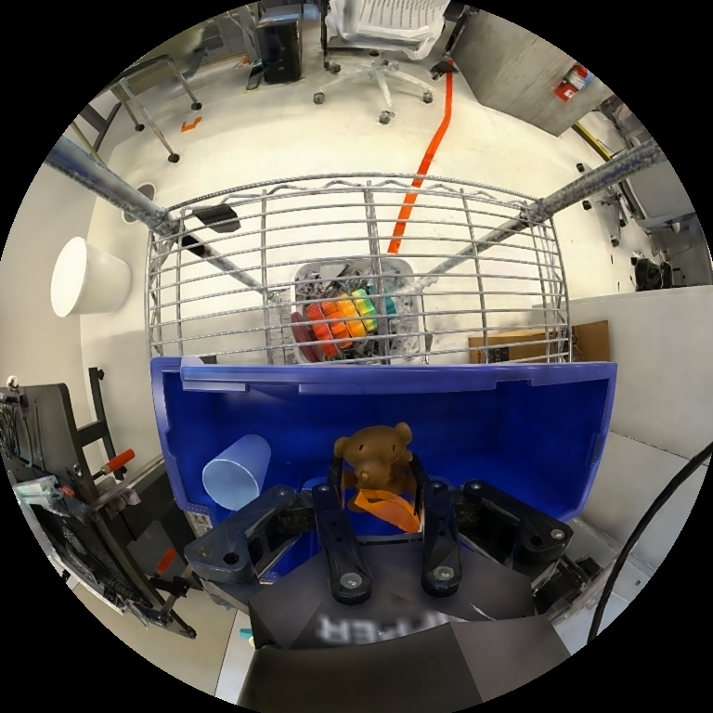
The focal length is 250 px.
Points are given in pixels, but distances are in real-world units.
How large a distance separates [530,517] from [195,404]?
250mm

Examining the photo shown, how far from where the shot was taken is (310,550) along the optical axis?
0.134 meters

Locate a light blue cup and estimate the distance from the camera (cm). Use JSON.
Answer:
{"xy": [241, 473], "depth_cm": 21.3}

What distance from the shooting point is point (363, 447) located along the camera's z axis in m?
0.132

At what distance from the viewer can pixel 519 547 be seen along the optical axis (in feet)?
0.187

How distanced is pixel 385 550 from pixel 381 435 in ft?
0.229

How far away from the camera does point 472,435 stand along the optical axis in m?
0.255

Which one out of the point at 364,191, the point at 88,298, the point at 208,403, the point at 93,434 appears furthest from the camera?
the point at 93,434

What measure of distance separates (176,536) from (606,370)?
1516 mm

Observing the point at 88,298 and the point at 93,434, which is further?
the point at 93,434

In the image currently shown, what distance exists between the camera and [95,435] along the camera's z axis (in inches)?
28.37

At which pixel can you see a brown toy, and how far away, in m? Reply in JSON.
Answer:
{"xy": [388, 456], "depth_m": 0.131}

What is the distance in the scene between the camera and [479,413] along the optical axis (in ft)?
0.833

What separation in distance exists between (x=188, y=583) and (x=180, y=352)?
50.5 centimetres

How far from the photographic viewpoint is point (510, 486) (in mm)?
191

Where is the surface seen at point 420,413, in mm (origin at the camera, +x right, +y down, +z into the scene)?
(64, 58, 247)

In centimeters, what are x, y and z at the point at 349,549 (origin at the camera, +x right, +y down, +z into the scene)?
(-0.2, 5.9, 6.2)

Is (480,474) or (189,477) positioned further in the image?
(480,474)

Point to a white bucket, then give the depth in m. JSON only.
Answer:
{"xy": [108, 278], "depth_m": 0.665}

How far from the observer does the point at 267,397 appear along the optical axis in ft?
0.765
